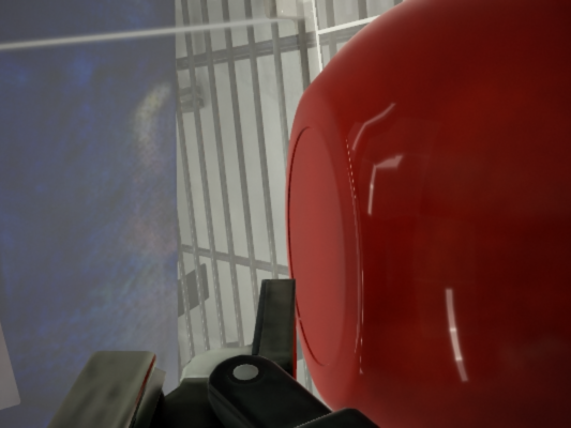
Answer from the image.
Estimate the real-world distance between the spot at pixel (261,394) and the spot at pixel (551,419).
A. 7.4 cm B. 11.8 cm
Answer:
A
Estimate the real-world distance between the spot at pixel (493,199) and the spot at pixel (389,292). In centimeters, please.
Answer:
3.0 cm
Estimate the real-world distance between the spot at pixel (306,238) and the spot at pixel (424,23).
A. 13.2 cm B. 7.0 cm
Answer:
B
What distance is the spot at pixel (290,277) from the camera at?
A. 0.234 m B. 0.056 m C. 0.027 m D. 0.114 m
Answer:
A
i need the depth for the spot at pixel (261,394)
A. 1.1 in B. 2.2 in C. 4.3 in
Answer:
C
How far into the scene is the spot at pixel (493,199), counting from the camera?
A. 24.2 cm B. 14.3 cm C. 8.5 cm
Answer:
B
